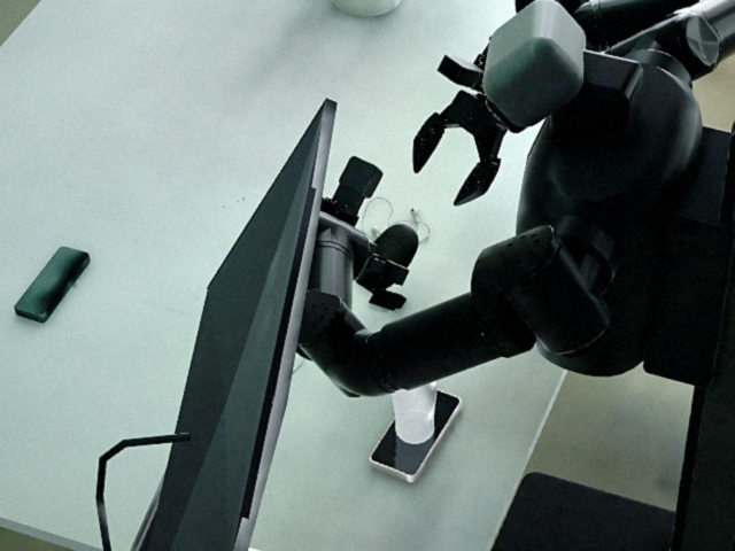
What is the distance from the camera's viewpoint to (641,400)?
12.037 feet

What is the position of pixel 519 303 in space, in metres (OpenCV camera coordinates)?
(0.171, 0.032, 2.064)

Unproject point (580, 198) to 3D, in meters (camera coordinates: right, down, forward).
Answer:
(0.245, -0.089, 2.113)

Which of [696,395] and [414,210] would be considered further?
[414,210]

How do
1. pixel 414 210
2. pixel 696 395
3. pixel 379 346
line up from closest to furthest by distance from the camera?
pixel 379 346 < pixel 696 395 < pixel 414 210

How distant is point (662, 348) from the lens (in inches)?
90.27

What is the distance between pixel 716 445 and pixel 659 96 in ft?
1.580

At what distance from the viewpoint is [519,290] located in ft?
6.716

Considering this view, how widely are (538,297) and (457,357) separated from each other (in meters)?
0.137

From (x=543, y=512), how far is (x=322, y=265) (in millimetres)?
917

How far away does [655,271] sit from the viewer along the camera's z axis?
2185 mm

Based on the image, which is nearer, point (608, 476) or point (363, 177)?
point (363, 177)

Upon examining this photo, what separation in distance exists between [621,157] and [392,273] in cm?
61.4

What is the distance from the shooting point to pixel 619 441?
3597mm

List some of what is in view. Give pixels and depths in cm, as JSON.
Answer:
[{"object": "phone", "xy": [394, 458], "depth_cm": 262.0}]

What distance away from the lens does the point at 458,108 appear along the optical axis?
9.149 feet

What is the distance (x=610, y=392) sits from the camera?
368.6 cm

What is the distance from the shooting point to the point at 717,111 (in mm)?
4273
